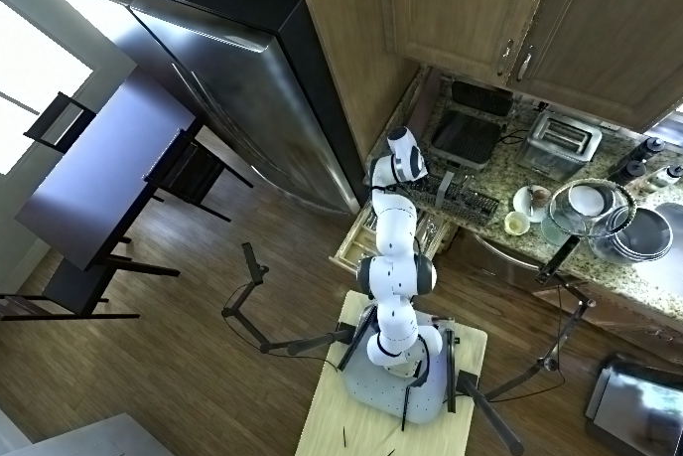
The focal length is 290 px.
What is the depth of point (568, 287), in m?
1.017
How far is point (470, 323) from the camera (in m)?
2.083
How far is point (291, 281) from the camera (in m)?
2.353
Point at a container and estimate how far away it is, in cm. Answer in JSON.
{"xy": [589, 216], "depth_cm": 111.1}
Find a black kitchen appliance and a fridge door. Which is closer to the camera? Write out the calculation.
Black kitchen appliance: pixel (458, 139), depth ~ 137.4 cm
Fridge door: pixel (224, 76), depth ~ 83.1 cm
Comparison: 83.1 < 137.4
Closer to the camera: fridge door
